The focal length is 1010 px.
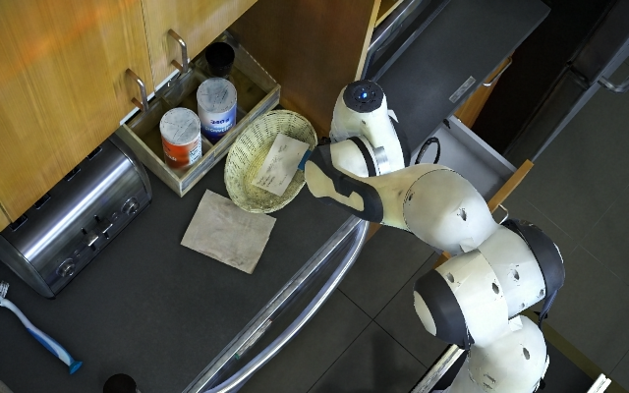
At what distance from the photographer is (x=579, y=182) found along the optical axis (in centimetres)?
308.4

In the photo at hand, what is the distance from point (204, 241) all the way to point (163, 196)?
0.423ft

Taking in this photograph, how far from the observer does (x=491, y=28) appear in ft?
7.397

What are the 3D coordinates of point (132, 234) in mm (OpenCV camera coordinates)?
(-366, 76, 2019)

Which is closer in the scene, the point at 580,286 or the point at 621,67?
the point at 580,286

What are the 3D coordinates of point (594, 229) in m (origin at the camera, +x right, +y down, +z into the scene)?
(0.844, 0.099, 3.034)

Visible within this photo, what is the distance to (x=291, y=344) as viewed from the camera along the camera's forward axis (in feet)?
9.304

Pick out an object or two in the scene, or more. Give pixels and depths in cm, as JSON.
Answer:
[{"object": "woven basket", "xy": [249, 196], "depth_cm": 206.4}, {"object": "brown paper", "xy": [222, 243], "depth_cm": 202.2}, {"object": "white index card", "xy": [268, 180], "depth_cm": 206.6}]

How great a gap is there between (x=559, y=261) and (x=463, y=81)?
0.887 m

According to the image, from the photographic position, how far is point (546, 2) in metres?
2.303

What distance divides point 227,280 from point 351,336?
0.928 metres

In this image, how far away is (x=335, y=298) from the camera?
9.492 feet

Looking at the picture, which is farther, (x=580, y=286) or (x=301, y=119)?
(x=580, y=286)

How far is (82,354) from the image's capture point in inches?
75.94

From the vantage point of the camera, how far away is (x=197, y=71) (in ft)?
6.745

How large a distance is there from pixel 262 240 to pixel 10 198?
673 mm

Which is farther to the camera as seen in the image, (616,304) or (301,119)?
(616,304)

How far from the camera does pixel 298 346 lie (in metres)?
2.836
